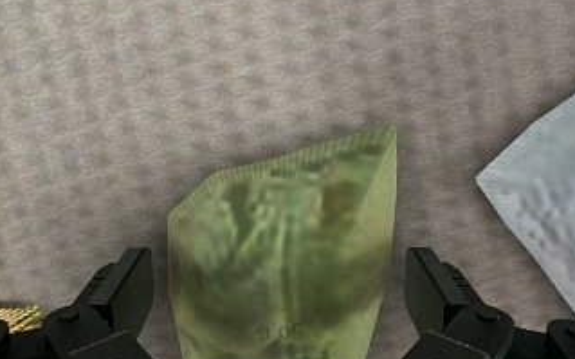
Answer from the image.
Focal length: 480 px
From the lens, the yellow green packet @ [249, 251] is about 15 cm away.
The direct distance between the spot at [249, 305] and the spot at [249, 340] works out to 1 cm.
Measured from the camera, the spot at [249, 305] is 15 cm away.
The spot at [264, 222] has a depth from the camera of 15 cm.
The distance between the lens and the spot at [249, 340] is 15 cm.
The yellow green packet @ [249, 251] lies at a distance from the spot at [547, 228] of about 10 cm.
